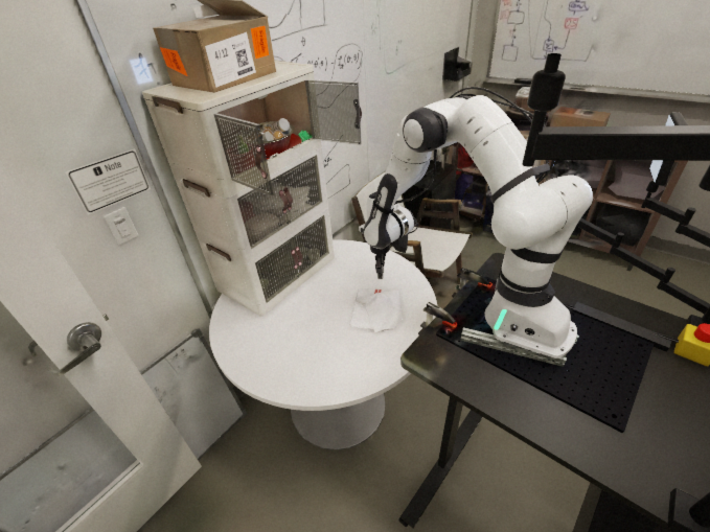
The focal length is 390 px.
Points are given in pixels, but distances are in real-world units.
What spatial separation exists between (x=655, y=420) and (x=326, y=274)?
1.202m

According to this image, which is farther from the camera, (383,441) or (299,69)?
(383,441)

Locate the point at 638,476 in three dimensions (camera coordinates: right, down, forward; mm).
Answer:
(561, 417, 779)

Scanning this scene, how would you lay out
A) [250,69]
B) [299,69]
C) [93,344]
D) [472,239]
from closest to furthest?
[93,344], [250,69], [299,69], [472,239]

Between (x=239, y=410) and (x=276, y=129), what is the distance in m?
1.404

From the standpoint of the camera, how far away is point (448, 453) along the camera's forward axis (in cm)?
163.4

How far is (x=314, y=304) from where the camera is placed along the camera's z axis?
62.10 inches

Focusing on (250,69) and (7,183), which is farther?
(250,69)

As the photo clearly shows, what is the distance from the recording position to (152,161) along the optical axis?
1.280 m

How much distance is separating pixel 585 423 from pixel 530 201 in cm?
51.2

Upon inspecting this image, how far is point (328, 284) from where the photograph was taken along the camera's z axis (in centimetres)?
166.8

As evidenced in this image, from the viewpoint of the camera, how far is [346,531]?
1.578 metres

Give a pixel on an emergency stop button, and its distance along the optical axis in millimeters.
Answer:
(699, 345), 958 millimeters

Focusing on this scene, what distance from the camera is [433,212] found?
99.02 inches

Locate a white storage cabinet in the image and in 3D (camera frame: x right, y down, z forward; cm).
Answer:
[208,151], at (-42.6, -33.4, 111.5)

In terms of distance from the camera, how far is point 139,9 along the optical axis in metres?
1.107

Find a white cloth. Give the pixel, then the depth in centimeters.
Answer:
(386,304), 154.2 centimeters

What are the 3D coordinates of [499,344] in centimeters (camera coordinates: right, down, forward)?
(37.4, 20.4, 101.2)

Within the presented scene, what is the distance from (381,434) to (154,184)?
149.6cm

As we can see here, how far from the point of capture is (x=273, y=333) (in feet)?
4.804

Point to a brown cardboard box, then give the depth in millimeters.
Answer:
(241,41), 1121 millimeters
